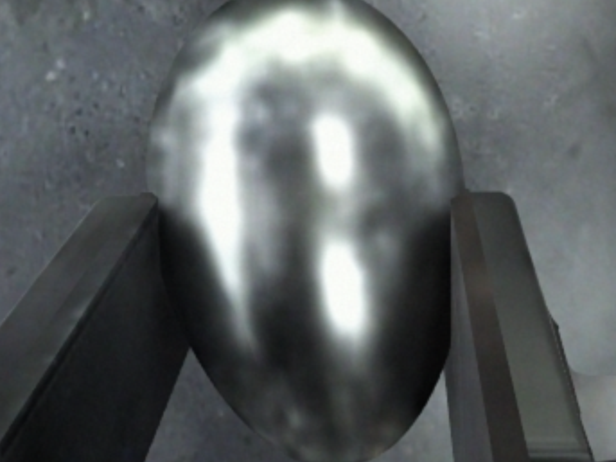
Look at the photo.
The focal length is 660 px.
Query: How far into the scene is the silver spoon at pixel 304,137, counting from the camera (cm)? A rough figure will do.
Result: About 7 cm.
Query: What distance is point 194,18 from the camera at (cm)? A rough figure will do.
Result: About 24 cm.
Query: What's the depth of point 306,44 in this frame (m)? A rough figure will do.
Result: About 0.07 m.
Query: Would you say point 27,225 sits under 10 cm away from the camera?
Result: No.
